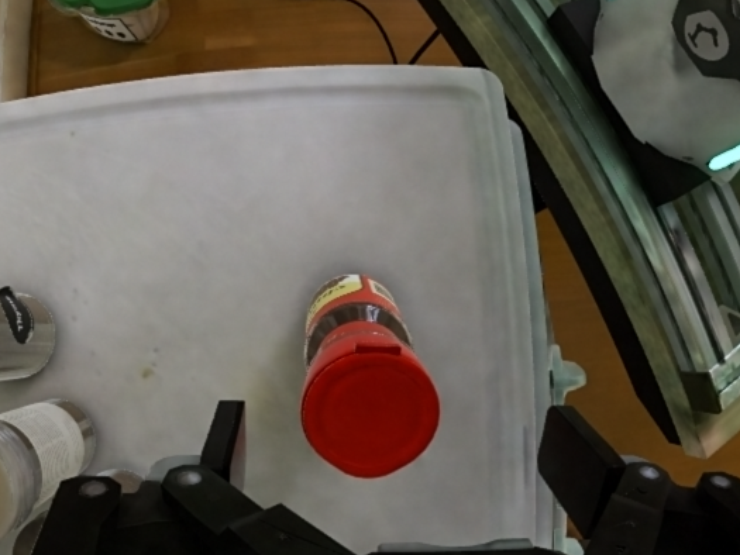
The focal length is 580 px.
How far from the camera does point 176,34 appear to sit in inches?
50.62

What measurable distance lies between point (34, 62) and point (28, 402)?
130.6 centimetres

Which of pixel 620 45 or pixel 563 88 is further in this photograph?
pixel 563 88

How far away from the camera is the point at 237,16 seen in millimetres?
1317

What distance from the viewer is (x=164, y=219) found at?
284 mm

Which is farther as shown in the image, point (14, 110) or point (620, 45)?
point (620, 45)

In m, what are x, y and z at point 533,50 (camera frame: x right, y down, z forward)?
(0.132, -0.184, 0.432)

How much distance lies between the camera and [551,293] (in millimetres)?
1350

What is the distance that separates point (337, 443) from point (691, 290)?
1.191 ft

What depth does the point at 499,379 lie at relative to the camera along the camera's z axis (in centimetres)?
30.3

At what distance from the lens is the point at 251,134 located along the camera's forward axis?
0.973 feet

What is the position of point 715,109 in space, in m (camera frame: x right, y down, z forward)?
(0.233, -0.120, 0.337)

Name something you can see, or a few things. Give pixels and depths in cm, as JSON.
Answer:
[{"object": "compost pail", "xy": [116, 0], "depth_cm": 103.7}]

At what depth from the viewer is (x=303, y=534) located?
8.5 centimetres

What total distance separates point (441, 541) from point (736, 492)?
0.21 m

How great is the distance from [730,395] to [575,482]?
37.0cm

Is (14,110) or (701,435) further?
(701,435)

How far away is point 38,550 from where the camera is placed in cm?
7.5
